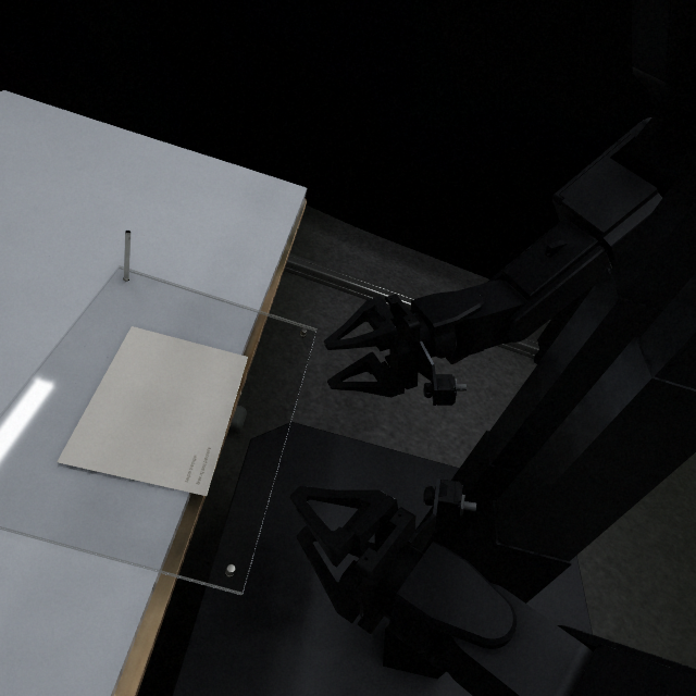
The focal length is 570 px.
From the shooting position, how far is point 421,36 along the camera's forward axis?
57.88 inches

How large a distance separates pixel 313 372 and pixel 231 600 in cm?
77.2

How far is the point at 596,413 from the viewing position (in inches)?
17.87

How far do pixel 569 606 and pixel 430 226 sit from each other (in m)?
1.20

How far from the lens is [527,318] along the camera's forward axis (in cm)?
68.6

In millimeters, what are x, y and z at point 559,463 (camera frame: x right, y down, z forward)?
(179, 98, 487)

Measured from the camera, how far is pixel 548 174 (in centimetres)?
160.5

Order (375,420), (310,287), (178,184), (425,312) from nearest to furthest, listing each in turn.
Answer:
(425,312) → (178,184) → (375,420) → (310,287)

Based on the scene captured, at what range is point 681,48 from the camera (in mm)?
510

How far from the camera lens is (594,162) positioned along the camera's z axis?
0.70 metres

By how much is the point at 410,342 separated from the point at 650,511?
1.17 metres

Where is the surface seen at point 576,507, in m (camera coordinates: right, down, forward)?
(0.201, 0.140, 0.505)

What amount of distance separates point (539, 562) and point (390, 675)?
0.34 m

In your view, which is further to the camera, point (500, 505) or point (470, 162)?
point (470, 162)

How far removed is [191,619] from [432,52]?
55.78 inches

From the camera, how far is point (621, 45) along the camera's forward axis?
136.3 centimetres

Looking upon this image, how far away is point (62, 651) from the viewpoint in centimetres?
39.9

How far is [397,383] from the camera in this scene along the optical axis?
67.8cm

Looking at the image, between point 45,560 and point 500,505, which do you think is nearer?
point 45,560

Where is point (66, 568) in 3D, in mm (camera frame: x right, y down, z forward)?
(-214, 168, 438)

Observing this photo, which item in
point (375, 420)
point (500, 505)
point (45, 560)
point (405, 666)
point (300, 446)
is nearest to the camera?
point (45, 560)

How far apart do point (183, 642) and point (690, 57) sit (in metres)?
1.06

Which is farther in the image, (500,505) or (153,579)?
(500,505)
